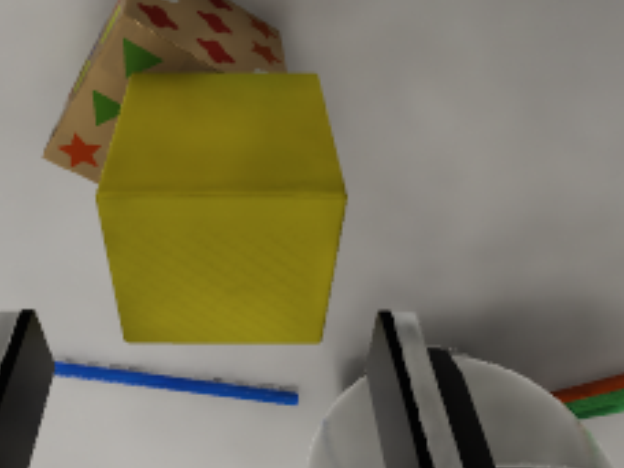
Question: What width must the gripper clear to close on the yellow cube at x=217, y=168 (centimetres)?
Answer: 4.9 cm.

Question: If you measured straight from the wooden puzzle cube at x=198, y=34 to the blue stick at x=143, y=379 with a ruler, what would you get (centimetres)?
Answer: 23.5 cm.

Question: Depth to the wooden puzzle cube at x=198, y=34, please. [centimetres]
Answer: 15.5 cm.

